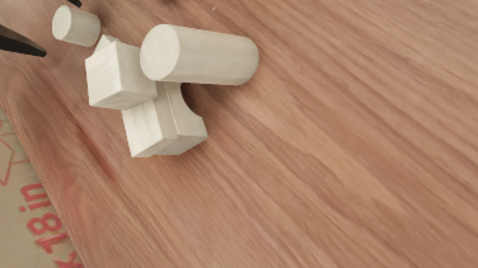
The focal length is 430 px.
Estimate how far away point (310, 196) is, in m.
0.233
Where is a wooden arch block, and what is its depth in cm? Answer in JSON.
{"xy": [190, 134], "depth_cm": 27.1}
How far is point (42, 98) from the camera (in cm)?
43.2
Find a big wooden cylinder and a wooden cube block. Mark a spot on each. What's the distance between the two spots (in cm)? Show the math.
Big wooden cylinder: pixel (201, 64), depth ~ 23.6 cm
Wooden cube block: pixel (118, 67), depth ~ 23.9 cm
Offset across the image ~ 4.6 cm
Depth offset = 23.9 - 23.6 = 0.3 cm
Distance = sqrt(offset across the image**2 + depth offset**2) = sqrt(4.6**2 + 0.3**2) = 4.6 cm
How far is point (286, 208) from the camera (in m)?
0.242
